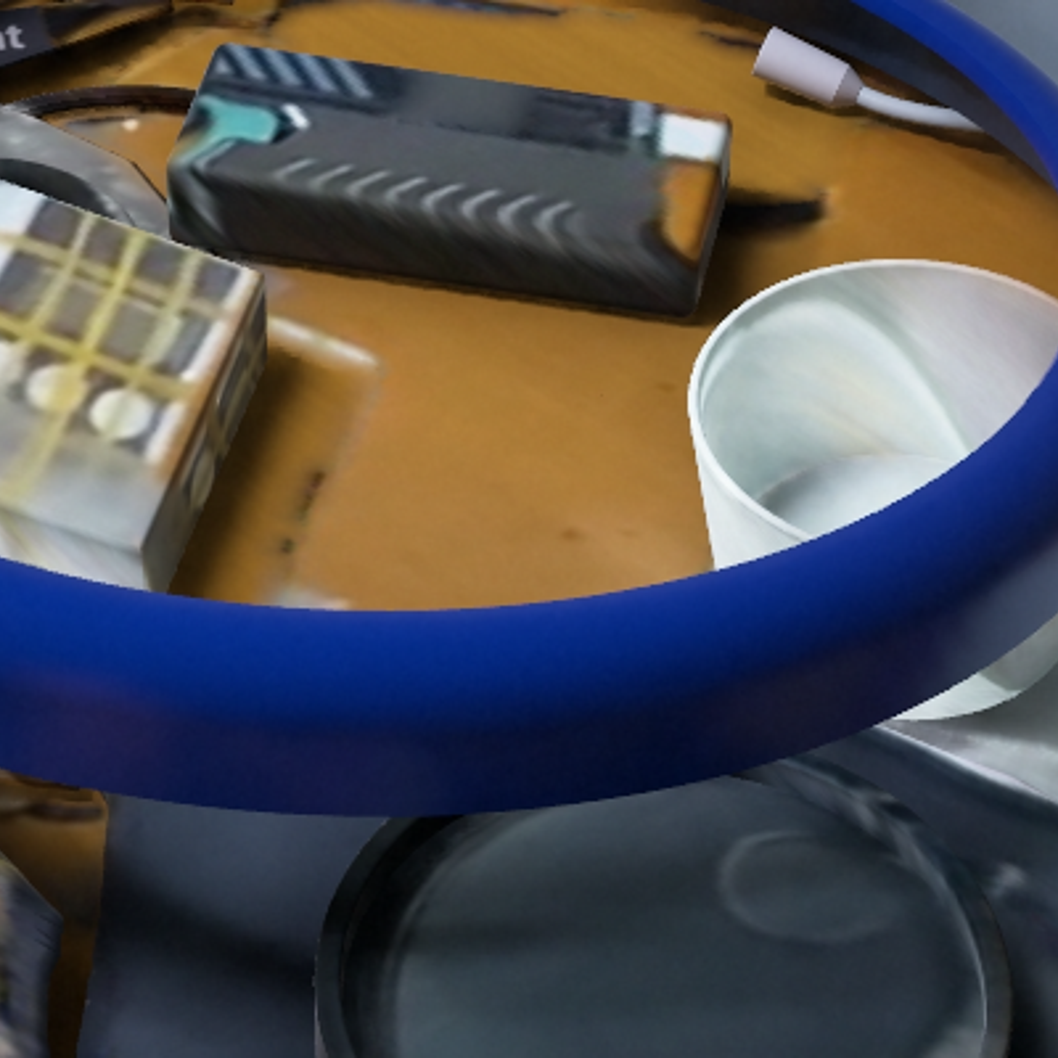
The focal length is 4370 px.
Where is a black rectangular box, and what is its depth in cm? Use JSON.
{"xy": [474, 202], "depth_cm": 70.0}
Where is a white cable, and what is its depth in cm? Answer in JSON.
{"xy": [800, 64], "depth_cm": 74.3}
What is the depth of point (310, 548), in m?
0.67
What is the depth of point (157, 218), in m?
0.72
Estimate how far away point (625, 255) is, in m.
0.70
